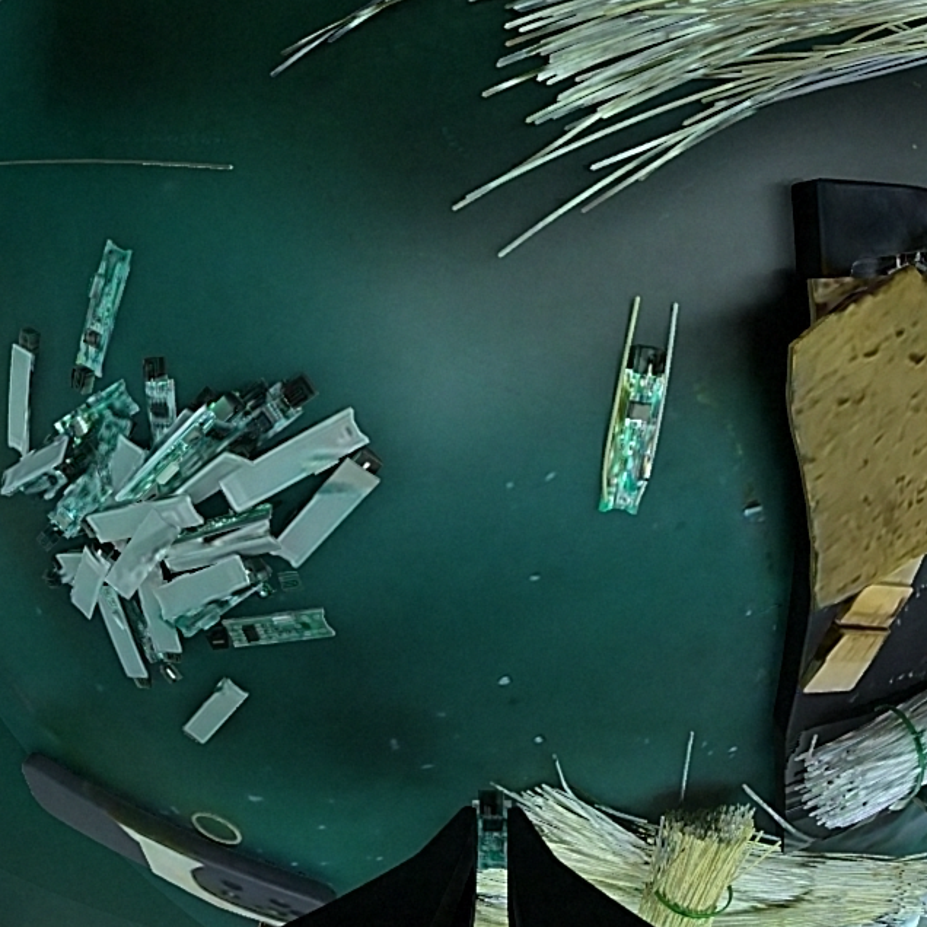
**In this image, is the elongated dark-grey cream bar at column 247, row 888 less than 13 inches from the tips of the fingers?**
yes

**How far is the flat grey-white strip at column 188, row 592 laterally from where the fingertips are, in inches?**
2.9 left

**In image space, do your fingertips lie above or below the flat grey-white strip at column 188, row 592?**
below

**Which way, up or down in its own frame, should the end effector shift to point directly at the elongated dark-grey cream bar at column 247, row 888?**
down

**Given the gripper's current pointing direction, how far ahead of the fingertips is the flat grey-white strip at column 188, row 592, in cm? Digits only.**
1.1

